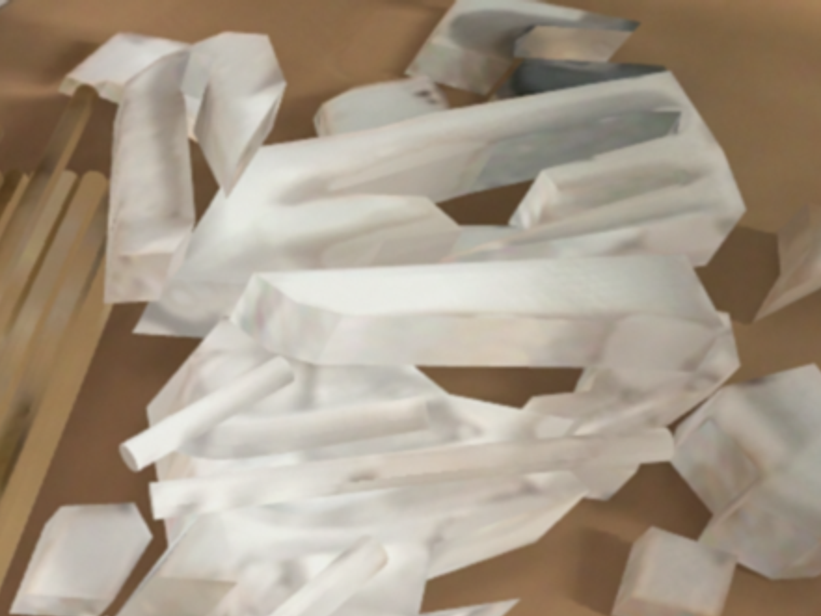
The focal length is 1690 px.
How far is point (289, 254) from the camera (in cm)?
25.0
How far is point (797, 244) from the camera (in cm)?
26.5
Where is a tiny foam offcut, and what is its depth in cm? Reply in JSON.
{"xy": [663, 574], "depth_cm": 21.6}
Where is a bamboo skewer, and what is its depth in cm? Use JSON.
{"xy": [6, 540], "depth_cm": 22.5}
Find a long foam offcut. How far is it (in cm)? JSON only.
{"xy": [548, 330], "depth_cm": 22.6}
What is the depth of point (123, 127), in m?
0.28
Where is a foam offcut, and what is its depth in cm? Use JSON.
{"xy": [788, 495], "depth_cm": 21.7}
